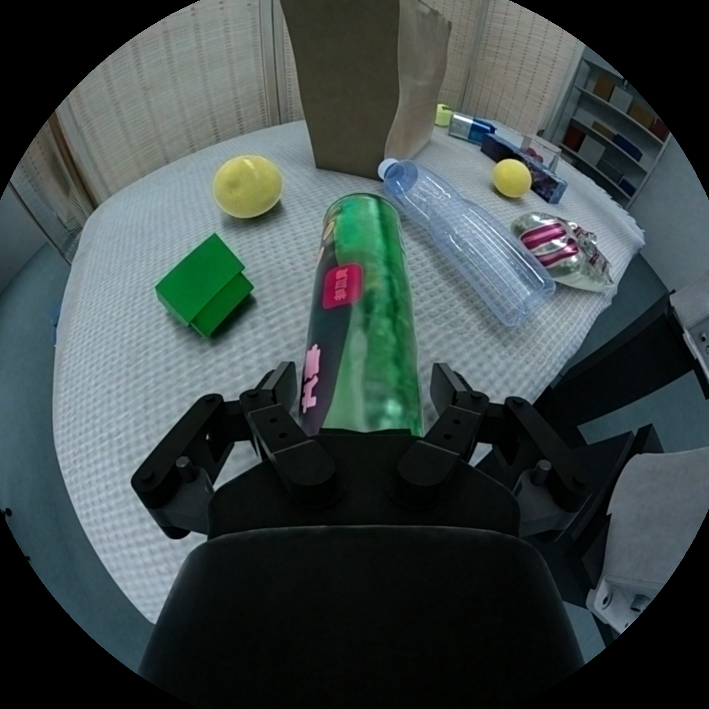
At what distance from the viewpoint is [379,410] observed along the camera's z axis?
10.5 cm

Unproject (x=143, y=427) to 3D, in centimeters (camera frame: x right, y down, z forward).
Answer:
(-15.9, 5.6, 15.2)

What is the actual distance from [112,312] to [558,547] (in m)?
0.49

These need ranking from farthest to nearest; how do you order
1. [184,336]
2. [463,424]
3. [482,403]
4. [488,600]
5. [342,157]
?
1. [342,157]
2. [184,336]
3. [482,403]
4. [463,424]
5. [488,600]

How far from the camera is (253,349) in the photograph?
18.5 cm

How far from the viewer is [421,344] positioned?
19.2 centimetres

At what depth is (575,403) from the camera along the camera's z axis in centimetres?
55.9

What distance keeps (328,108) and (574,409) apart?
0.87 m

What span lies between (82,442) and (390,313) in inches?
10.91

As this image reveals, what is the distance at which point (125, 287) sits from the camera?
8.39 inches

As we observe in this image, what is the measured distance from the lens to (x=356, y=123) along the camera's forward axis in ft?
0.78

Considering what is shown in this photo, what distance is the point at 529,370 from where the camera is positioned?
18.5 cm

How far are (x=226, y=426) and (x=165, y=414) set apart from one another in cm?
10.5

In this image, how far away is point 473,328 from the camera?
7.91 inches

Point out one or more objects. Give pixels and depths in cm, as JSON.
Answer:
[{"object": "green can", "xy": [353, 363], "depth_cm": 11.4}, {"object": "blue box", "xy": [553, 186], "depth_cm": 30.5}, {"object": "water bottle", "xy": [493, 278], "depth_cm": 17.5}, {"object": "yellow pear", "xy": [233, 191], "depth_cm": 20.9}]

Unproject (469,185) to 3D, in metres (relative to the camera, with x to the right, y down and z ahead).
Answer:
(0.174, -0.257, 0.322)

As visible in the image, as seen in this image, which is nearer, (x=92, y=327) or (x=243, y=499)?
(x=243, y=499)

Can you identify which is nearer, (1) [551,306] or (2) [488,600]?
(2) [488,600]
